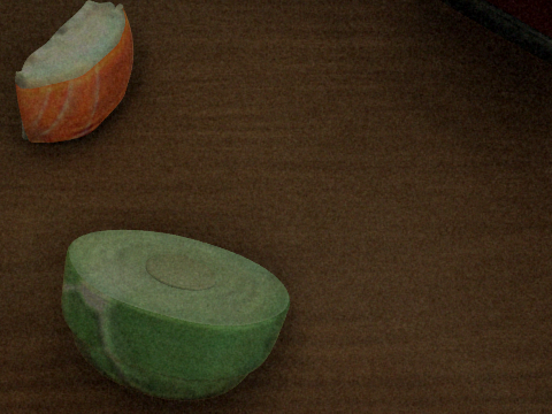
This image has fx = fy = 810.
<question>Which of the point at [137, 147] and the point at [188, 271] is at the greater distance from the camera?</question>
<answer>point at [137, 147]</answer>
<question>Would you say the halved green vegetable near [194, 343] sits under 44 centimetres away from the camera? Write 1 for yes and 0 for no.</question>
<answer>1</answer>
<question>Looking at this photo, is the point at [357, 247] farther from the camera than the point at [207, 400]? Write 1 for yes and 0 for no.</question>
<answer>1</answer>
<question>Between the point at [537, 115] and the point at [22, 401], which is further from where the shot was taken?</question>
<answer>point at [537, 115]</answer>
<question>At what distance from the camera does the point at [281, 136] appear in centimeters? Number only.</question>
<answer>29.6</answer>
